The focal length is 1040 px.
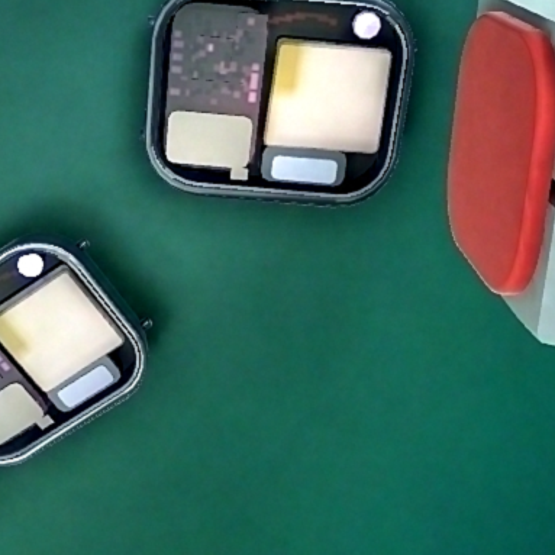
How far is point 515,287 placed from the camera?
121 mm

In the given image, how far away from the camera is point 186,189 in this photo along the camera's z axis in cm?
18.2

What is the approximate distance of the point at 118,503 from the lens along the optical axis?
221mm

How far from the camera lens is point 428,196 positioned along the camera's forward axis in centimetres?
19.8

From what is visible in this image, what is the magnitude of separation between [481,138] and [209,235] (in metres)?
0.079

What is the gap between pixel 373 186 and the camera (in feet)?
0.605

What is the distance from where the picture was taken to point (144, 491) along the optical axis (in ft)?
0.723

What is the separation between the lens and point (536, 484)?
0.225m

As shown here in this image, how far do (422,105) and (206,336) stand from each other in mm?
61

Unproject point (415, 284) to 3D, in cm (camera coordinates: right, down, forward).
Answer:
(2.7, 0.1, 20.5)

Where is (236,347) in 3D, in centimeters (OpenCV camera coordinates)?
(-0.8, 1.4, 20.8)

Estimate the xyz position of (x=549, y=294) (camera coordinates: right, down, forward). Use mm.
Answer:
(30, 2, 116)

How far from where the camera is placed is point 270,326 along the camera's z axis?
207 mm

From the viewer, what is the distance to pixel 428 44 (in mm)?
186
